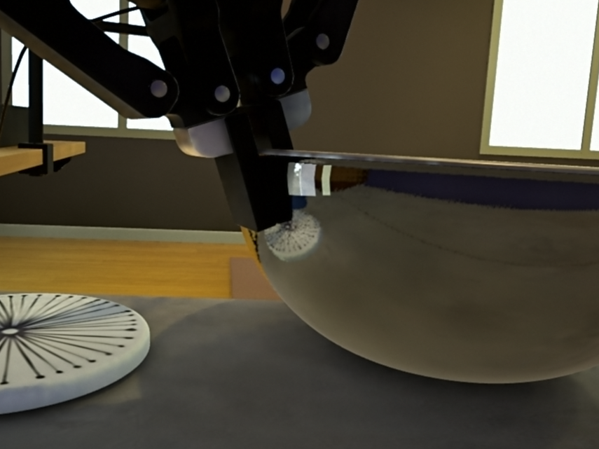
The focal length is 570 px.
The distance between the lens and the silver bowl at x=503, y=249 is 0.15m.
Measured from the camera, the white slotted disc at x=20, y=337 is 0.20m away.
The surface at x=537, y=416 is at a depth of 0.19m.
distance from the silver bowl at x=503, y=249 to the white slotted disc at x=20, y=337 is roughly 0.17m
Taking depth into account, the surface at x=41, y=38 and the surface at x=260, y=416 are 0.13m apart.
